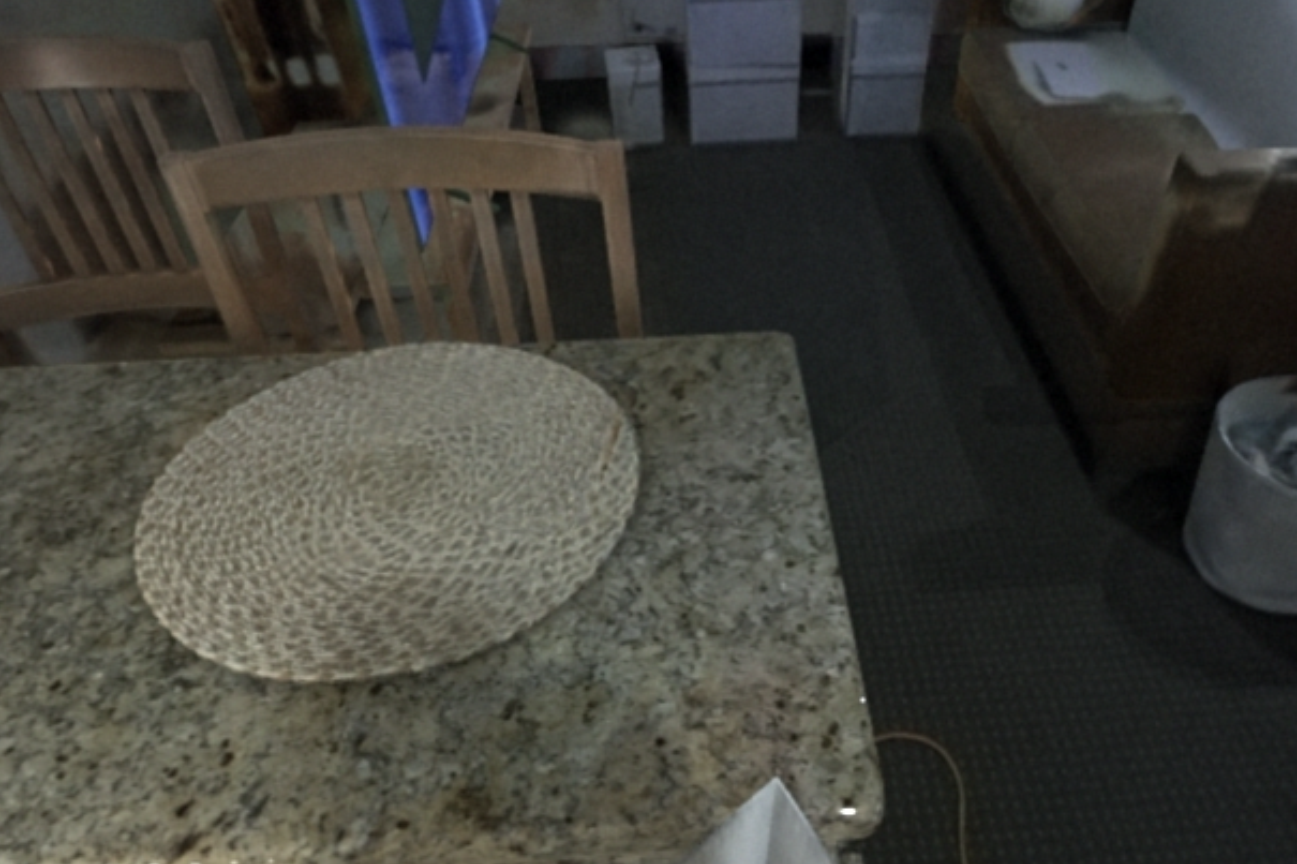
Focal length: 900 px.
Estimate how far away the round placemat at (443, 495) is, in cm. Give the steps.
Real size ≈ 37.3 cm
Opposite edges: (141, 588), (636, 436)
Size in the image = √((636 − 141)² + (588 − 436)²) = 518 px
Distance from the camera = focal length × real size / size in the image = 900 × 37.3 / 518 = 64.8 cm
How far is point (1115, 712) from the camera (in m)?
1.70
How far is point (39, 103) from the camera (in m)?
1.18
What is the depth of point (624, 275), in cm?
100.4
